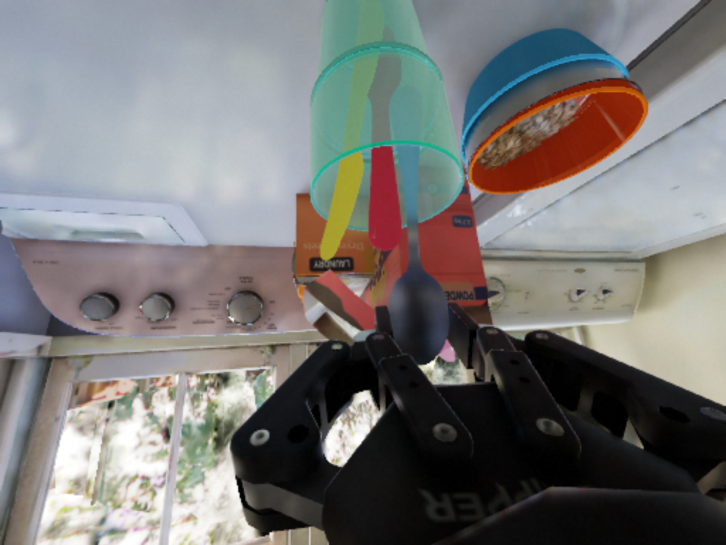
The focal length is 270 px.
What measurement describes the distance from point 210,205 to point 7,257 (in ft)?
1.911

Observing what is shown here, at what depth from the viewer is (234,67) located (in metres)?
0.215

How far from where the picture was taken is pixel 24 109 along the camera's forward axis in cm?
23.7

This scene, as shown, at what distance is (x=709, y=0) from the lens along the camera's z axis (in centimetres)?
23.3

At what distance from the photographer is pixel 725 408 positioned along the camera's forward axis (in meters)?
0.074

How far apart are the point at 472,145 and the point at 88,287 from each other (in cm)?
64.4

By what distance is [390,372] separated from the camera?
90 mm

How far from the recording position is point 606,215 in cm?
50.8

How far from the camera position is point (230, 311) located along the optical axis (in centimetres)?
54.0

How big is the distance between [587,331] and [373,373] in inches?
49.73

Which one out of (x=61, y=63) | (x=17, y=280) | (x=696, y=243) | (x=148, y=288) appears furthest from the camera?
(x=696, y=243)

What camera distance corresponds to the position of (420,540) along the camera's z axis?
51 mm

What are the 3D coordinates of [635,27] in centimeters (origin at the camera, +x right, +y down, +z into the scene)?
(20.2, -18.1, 20.3)

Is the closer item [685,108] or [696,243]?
[685,108]

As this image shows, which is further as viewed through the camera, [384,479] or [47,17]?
[47,17]

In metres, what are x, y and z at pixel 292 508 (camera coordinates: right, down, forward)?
(-0.017, 0.059, 0.068)

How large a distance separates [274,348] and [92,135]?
2.156 feet
